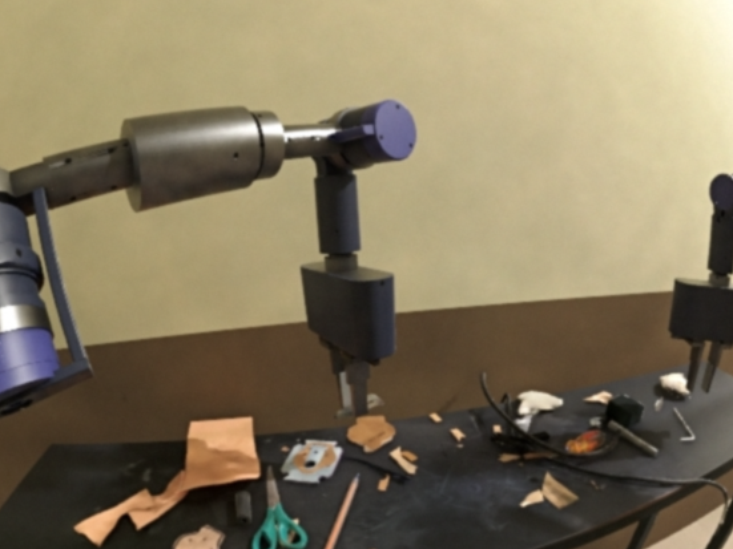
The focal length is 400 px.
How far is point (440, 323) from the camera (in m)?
0.713
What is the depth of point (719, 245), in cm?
42.7
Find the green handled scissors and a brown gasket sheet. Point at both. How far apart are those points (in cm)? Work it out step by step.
Green handled scissors: at (276, 507), depth: about 45.4 cm
Brown gasket sheet: at (369, 432), depth: about 61.7 cm
Offset across the image: about 12.7 cm
Depth offset = 61.7 - 45.4 = 16.3 cm
Distance = sqrt(offset across the image^2 + depth offset^2) = sqrt(12.7^2 + 16.3^2) = 20.7 cm
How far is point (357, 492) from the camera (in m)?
0.492
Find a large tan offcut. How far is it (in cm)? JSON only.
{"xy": [100, 524], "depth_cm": 39.6}
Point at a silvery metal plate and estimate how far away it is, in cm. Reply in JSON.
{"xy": [294, 471], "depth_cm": 52.9}
